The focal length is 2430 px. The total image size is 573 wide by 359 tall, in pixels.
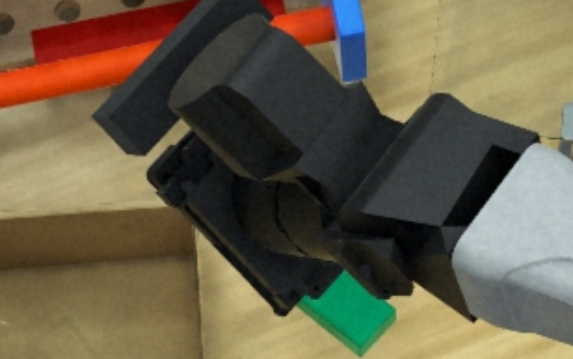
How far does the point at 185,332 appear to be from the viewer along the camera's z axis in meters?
1.358

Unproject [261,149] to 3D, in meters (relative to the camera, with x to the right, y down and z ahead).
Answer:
(-0.011, -0.013, 1.050)

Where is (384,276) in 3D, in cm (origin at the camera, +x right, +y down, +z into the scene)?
(4.1, 4.1, 102.1)

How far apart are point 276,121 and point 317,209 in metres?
0.053

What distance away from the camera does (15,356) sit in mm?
1357

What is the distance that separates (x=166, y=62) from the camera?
110.5cm

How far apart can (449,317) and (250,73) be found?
14.47 inches

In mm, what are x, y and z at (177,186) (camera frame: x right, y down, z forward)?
(-52, 4, 1148)

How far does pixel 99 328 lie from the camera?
4.466 ft

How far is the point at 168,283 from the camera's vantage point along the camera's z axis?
1371mm

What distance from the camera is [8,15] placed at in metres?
1.444

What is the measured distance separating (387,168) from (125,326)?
0.388 meters

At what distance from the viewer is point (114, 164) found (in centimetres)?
140.8

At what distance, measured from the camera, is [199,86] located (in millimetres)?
1050

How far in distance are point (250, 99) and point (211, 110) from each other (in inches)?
1.06

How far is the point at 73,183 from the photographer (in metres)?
1.404
